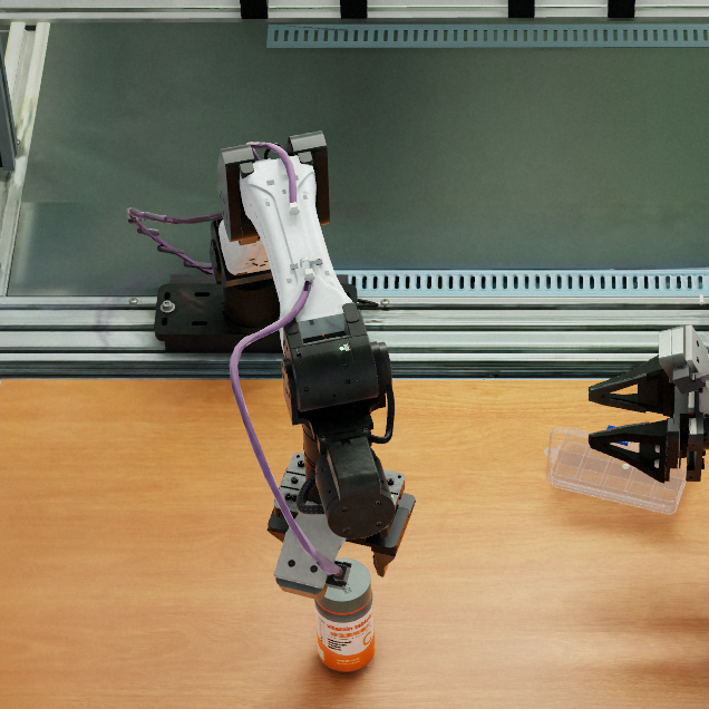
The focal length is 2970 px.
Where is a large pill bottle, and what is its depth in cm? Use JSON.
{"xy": [358, 646], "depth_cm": 268.9}
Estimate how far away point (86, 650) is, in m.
2.739
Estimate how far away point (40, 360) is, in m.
2.986
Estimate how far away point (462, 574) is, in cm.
279.1
